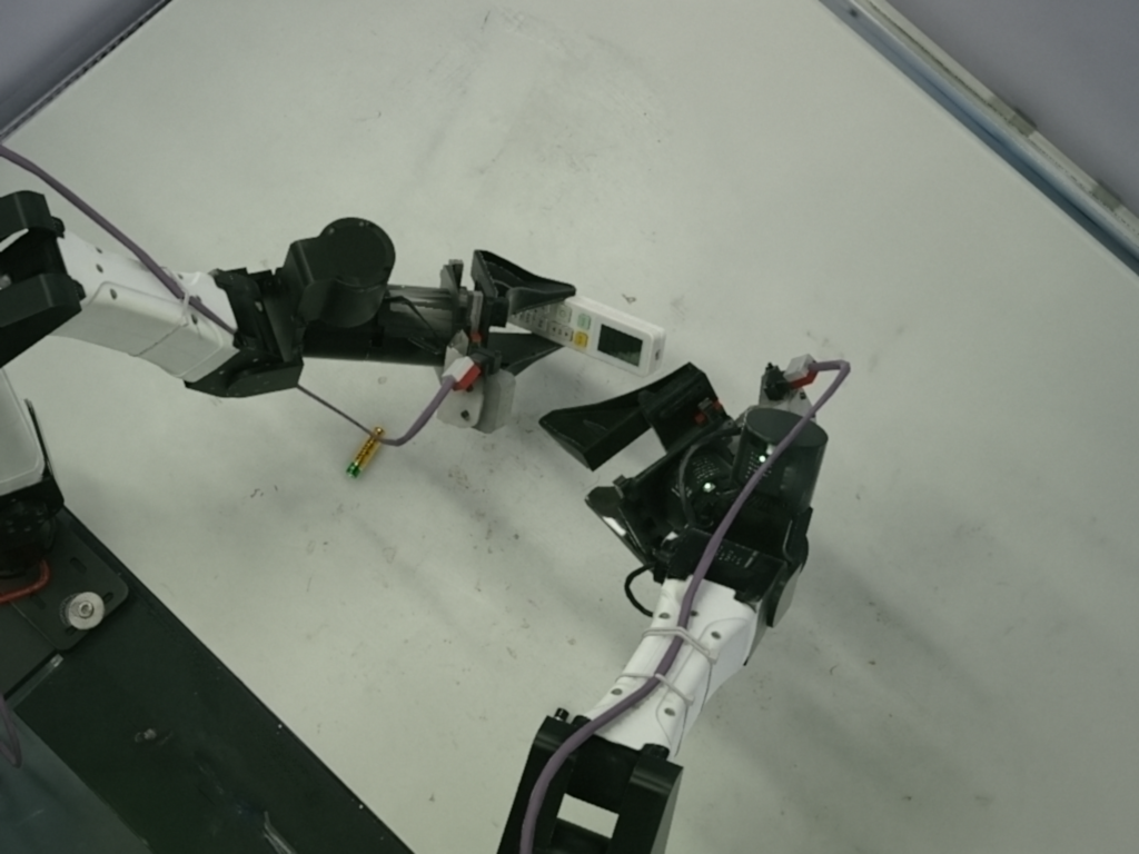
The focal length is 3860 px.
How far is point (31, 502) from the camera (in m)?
2.784
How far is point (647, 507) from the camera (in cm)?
265.3
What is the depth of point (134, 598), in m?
2.892
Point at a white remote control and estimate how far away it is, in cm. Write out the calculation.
Position in the image: (593, 333)
Edge pixels: (580, 352), (600, 302)
Size in the image = √((600 − 580)² + (352 − 302)²) = 54 px
Actual size ≈ 3.9 cm
Distance = focal length × actual size ÷ size in the image = 3860 × 3.9 ÷ 54 = 278.8 cm
